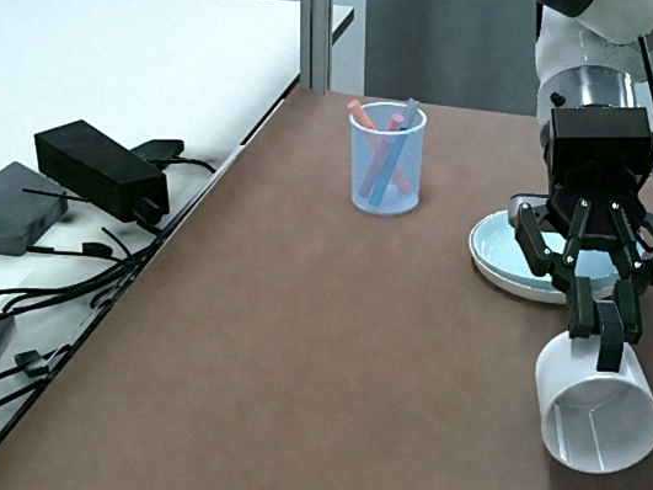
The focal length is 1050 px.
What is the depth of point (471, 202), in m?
1.303
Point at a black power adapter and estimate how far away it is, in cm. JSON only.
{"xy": [64, 149], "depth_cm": 130.0}
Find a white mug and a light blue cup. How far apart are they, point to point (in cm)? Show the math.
White mug: at (584, 406), depth ≈ 89.8 cm
Light blue cup: at (373, 191), depth ≈ 126.0 cm
Offset in the image plane ≈ 24.7 cm
Depth offset = 126.0 − 89.8 = 36.2 cm
Total distance = √(offset in the image plane² + depth offset²) = √(24.7² + 36.2²) = 43.8 cm
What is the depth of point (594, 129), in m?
0.867
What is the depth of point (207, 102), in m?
1.569
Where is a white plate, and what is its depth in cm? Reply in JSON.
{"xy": [546, 296], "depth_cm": 109.2}
